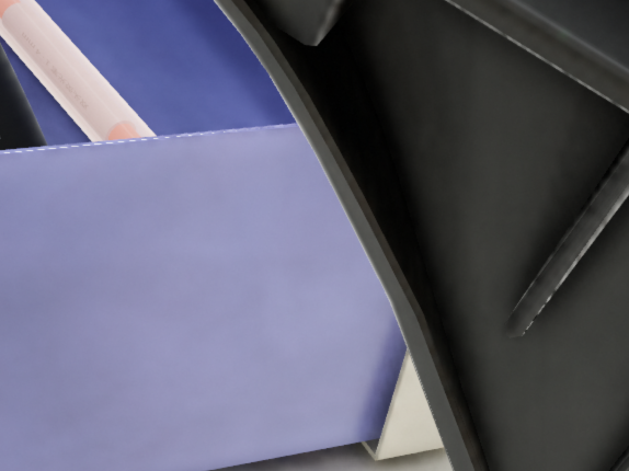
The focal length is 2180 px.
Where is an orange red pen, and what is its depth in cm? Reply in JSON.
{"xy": [75, 70], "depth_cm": 46.3}
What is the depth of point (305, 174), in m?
0.355
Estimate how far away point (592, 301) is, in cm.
24.6
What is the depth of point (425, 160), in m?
0.243
